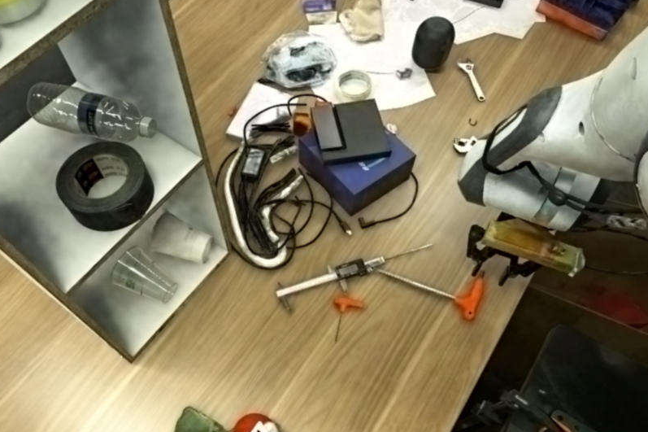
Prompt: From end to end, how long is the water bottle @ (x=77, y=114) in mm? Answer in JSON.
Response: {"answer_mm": 176}

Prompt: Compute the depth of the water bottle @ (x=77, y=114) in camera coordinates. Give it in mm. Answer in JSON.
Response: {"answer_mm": 722}

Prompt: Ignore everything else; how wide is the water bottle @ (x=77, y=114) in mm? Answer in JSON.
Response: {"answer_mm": 67}

